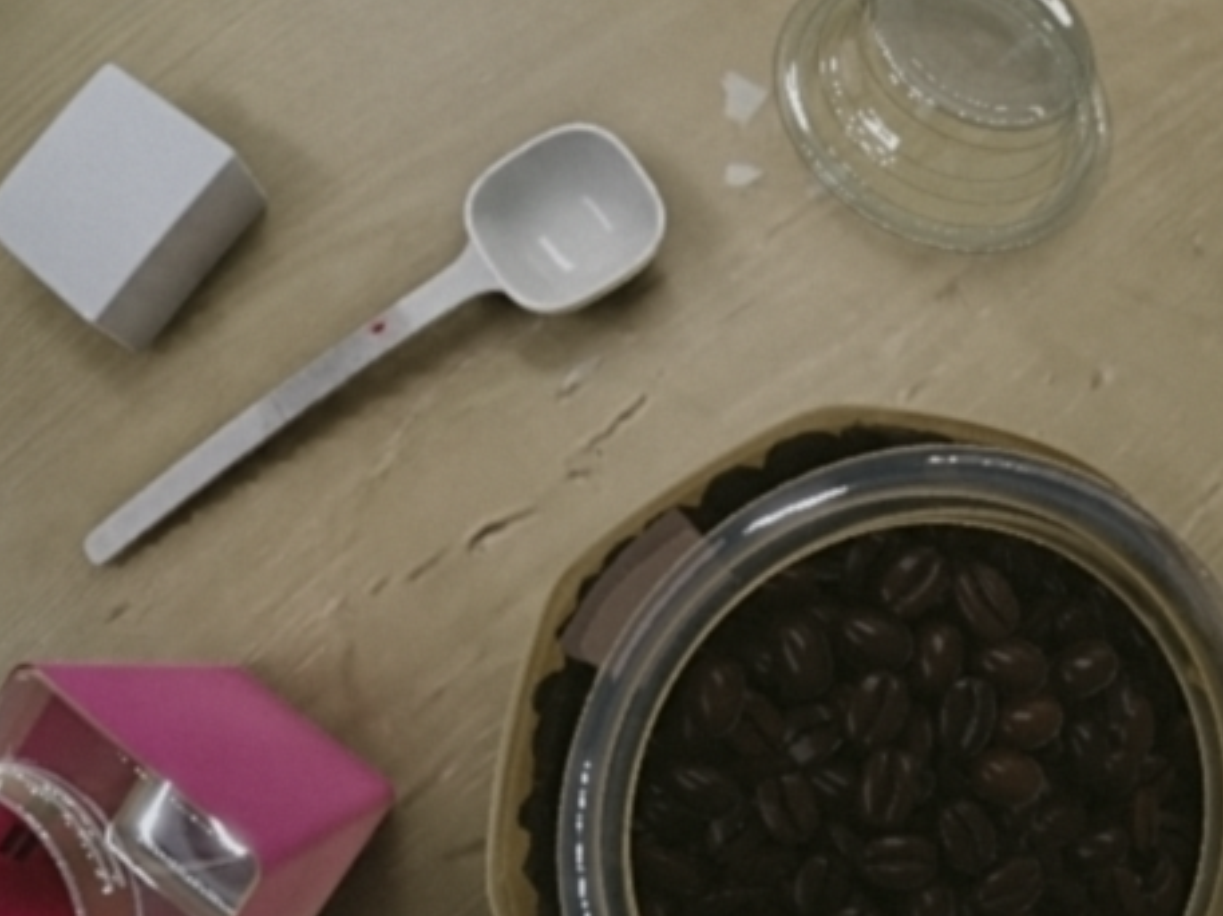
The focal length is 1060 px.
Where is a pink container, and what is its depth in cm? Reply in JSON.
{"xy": [236, 853], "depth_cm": 15.1}
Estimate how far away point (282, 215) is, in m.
0.261
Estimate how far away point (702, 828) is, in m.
0.136
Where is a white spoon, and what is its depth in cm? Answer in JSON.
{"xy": [560, 188], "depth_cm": 25.7}
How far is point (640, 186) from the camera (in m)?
0.245
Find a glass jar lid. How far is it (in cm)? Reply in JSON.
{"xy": [951, 100], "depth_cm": 22.2}
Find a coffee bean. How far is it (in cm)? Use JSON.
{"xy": [801, 676], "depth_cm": 12.8}
